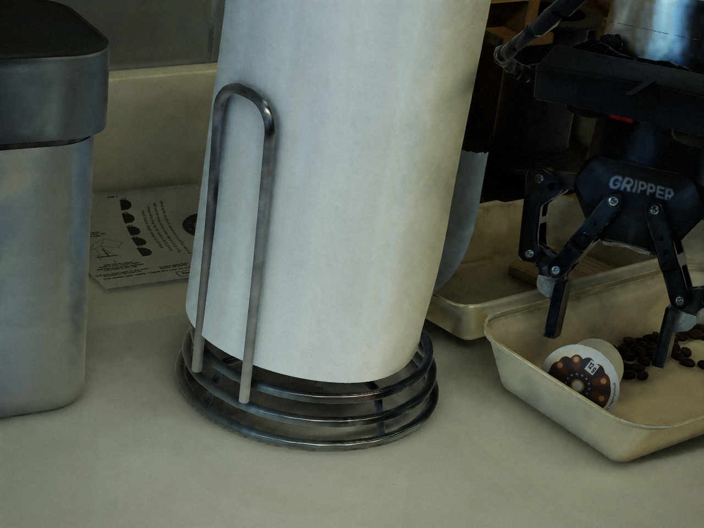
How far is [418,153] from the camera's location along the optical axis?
85.6 centimetres

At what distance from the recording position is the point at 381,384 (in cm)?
99.8

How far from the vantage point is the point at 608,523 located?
886 mm

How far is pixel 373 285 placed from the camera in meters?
0.879

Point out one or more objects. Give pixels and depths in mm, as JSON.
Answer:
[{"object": "paper towel holder", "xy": [428, 360], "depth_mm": 962}]

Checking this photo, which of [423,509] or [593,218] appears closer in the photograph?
[423,509]

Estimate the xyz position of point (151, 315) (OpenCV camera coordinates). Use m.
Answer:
(-0.133, 0.034, 1.045)

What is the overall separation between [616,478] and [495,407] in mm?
96

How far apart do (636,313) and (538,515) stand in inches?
9.84

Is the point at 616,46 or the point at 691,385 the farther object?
the point at 691,385

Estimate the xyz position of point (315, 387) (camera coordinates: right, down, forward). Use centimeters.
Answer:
(-2.2, 7.7, 98.5)

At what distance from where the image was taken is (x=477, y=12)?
2.773 feet

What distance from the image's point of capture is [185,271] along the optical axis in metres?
1.105

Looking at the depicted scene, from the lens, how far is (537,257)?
0.985 m

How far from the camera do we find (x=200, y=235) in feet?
3.012

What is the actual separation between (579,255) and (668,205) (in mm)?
63

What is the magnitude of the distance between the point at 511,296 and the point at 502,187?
0.261m
